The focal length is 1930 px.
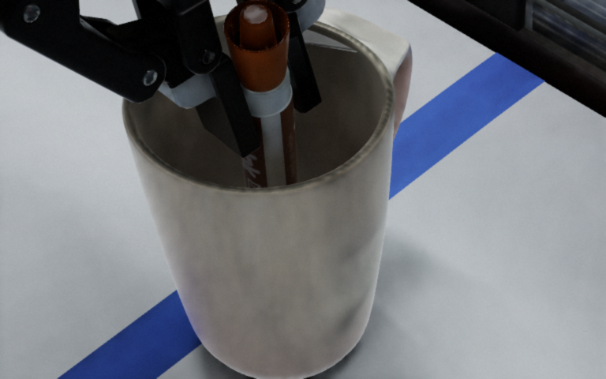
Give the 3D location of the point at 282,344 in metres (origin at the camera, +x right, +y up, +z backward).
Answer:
(-0.006, -0.049, -0.605)

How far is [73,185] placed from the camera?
69.7 centimetres

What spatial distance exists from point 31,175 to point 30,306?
63 mm

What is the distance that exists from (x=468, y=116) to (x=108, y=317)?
158 mm

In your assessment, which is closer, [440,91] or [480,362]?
[480,362]

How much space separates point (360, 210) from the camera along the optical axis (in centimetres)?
57.1

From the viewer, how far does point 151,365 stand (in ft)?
2.092

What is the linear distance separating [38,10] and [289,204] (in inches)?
3.86

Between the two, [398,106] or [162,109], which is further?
[398,106]

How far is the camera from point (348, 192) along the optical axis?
55.9 centimetres

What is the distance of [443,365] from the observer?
0.634 m

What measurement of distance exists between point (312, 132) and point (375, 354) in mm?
77

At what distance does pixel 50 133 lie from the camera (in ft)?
2.351

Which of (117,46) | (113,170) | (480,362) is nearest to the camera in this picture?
(117,46)

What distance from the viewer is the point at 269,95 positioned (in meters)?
0.561

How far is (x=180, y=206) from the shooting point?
562mm

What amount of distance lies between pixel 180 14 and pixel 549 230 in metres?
0.200

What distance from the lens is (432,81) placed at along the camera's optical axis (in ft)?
2.391

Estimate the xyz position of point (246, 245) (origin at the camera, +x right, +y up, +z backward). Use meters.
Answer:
(-0.017, -0.016, -0.564)

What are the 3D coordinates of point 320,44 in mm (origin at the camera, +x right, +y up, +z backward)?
(5, 45, -596)

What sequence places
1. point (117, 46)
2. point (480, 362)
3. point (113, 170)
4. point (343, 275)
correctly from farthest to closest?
1. point (113, 170)
2. point (480, 362)
3. point (343, 275)
4. point (117, 46)

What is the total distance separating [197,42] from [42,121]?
198 mm

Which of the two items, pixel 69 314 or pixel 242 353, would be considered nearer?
pixel 242 353
